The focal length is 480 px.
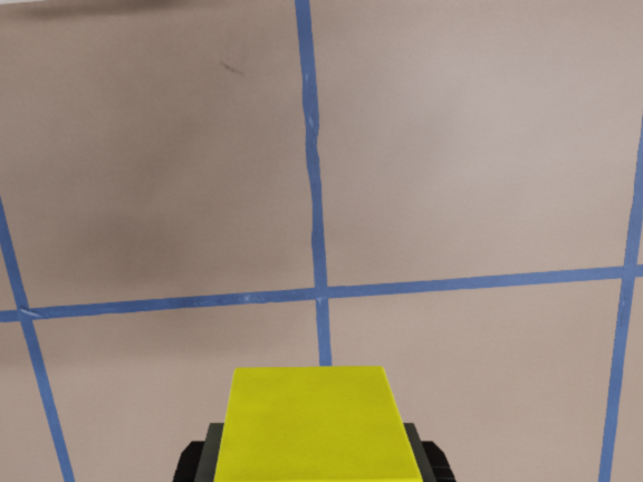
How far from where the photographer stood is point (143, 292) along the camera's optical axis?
37.6cm

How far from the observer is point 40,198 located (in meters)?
0.351

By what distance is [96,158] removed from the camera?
345mm

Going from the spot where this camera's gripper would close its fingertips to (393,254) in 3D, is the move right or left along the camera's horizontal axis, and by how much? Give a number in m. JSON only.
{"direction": "right", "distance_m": 0.058}

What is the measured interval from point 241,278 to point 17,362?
0.672ft

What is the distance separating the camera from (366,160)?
1.157ft

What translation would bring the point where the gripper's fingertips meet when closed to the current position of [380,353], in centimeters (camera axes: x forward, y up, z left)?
(25.1, -2.6, -5.1)

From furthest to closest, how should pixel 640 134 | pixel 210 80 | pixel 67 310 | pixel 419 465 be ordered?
pixel 67 310 > pixel 640 134 > pixel 210 80 > pixel 419 465

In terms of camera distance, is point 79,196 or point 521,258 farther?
point 521,258

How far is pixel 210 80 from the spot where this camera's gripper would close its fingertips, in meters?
0.267

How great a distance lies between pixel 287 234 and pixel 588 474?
0.345m

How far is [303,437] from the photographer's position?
125 millimetres

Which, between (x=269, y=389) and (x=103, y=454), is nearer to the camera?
(x=269, y=389)

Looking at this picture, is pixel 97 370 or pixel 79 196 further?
pixel 97 370

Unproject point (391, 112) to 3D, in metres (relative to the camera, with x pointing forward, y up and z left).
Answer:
(0.344, 0.091, -0.049)

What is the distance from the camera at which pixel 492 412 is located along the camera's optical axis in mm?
419

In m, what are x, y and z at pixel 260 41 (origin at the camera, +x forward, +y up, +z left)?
(0.327, 0.135, 0.042)

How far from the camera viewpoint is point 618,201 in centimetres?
36.9

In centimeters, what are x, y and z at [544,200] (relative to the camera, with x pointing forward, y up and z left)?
(36.6, 3.0, -16.4)

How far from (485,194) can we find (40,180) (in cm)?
32.9

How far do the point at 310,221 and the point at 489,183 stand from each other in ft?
0.439

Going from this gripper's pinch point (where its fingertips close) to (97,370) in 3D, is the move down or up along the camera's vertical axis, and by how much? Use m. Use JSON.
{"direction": "down", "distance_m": 0.043}

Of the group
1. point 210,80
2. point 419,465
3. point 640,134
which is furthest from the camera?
point 640,134

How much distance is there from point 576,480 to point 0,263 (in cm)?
52.1

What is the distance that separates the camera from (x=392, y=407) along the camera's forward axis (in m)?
0.138

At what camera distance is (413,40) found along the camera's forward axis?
0.331m

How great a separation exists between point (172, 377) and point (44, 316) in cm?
11.5
